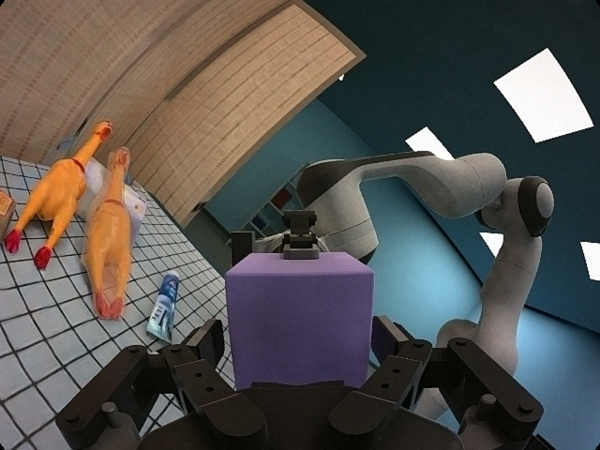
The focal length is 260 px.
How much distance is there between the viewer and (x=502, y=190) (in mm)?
406

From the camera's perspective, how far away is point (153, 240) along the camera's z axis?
57.0 cm

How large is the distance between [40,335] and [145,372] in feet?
0.802

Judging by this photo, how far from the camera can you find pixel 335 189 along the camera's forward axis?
0.368m

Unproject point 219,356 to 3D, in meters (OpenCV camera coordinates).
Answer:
(-0.044, 0.072, 0.122)

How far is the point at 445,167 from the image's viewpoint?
0.380 meters

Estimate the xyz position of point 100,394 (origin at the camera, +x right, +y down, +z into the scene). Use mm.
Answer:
(-62, 53, 50)

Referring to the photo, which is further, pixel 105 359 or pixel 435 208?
pixel 435 208

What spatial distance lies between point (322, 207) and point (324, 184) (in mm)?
35

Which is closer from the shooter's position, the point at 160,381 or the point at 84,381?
the point at 160,381

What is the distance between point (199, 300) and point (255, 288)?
1.631 feet

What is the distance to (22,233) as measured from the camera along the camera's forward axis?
21.0cm

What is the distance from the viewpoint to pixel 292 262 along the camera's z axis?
0.139 meters

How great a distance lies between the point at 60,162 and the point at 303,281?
1.412ft

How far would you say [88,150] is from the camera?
0.333m

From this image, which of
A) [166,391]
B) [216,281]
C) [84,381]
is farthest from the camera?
[216,281]

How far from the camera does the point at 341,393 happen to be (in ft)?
0.218
